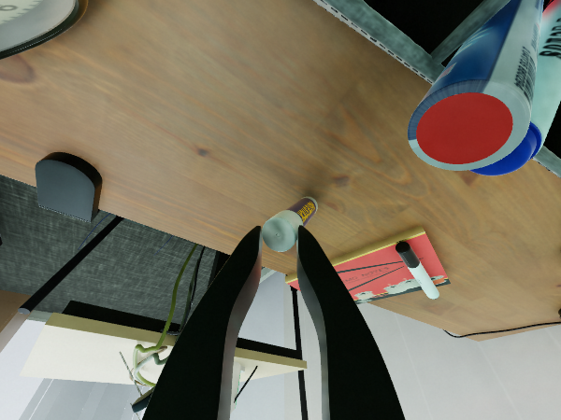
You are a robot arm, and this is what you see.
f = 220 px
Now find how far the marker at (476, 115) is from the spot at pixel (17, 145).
10.2 inches
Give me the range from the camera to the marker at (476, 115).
1.3 inches
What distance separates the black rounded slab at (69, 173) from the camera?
6.6 inches
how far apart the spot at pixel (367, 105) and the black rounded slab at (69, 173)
8.7 inches
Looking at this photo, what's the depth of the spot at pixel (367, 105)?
5.5 inches
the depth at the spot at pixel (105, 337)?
15.5 inches
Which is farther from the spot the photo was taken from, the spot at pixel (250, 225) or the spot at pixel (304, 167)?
The spot at pixel (250, 225)
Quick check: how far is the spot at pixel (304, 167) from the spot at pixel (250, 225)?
3.5 inches
